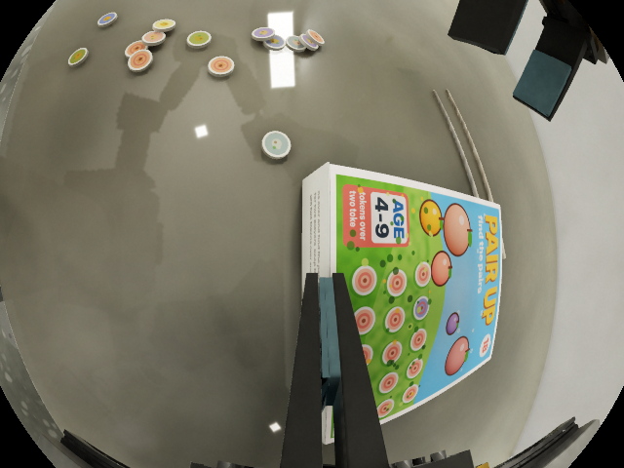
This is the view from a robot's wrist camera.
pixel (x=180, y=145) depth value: 11.2cm
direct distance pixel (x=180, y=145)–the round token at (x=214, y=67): 5.7cm
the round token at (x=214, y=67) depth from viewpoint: 11.6cm
